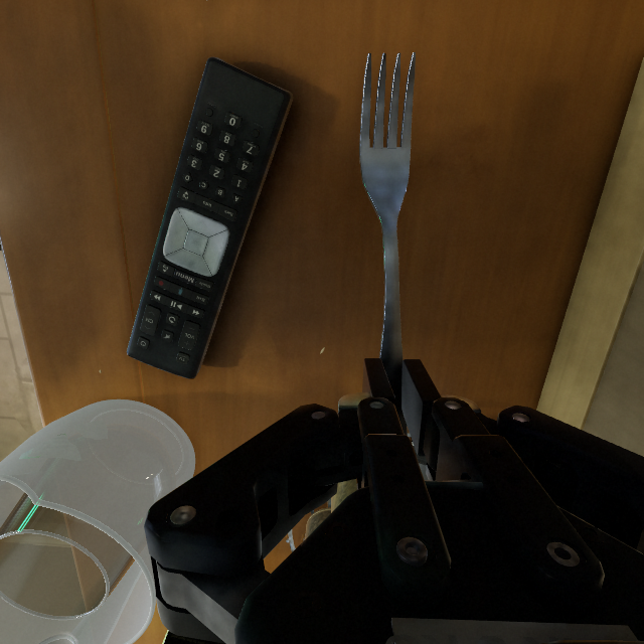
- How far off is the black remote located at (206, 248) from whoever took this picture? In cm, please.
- about 24.2 centimetres
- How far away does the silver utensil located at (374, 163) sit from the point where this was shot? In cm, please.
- about 17.5 centimetres
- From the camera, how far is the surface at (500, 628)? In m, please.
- about 0.061 metres
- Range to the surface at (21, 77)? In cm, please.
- about 23.6 centimetres
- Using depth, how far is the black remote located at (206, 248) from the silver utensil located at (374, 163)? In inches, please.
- about 4.6 inches
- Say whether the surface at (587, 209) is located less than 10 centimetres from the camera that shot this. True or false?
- false
